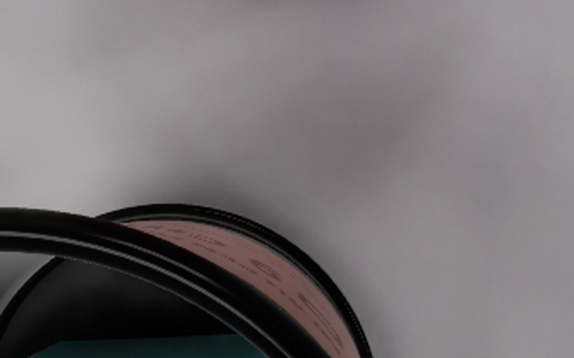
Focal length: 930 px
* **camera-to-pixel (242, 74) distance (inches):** 7.6
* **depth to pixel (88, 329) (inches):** 7.5
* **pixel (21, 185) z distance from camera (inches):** 7.6
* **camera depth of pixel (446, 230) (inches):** 7.5
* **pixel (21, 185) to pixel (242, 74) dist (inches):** 2.0
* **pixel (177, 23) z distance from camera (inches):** 7.6
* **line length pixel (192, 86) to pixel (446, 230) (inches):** 2.4
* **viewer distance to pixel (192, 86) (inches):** 7.6
